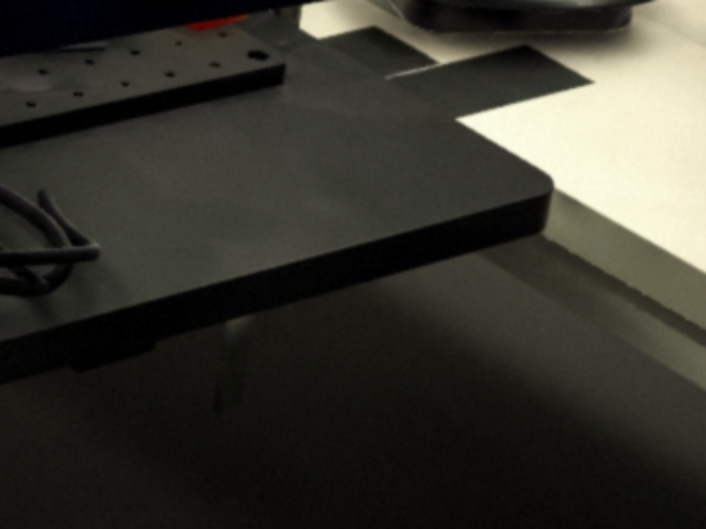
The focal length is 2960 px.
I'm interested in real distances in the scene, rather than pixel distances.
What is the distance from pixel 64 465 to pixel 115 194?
1.287m

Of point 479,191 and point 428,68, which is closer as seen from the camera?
point 479,191

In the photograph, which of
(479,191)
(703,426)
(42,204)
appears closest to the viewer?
(42,204)

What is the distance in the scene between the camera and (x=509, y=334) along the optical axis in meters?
2.793

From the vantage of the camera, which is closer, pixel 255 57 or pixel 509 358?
pixel 255 57

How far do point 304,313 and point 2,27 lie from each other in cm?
192.2

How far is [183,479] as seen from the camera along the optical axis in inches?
97.92

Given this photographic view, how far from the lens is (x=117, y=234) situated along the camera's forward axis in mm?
1185

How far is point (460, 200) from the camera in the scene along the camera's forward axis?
1258mm

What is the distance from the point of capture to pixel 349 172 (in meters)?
1.267

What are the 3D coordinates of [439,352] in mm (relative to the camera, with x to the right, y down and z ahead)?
(80, 82, 2742)

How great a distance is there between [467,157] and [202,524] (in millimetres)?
1174

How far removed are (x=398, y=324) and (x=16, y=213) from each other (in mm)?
1603

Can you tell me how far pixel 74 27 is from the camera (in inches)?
34.18

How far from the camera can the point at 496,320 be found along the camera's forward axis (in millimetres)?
2812

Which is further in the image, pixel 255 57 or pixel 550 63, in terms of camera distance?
pixel 550 63

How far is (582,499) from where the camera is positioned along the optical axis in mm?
2546

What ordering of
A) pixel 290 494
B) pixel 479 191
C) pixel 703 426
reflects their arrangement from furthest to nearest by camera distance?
pixel 703 426 → pixel 290 494 → pixel 479 191

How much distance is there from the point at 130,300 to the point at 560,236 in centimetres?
28.8

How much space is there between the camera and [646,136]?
1.420 m

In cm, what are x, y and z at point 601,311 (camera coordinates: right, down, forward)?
(11.5, 2.2, 136.9)

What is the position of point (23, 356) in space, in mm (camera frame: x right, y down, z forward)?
(-123, 34, 1107)

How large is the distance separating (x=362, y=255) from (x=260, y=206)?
49 mm
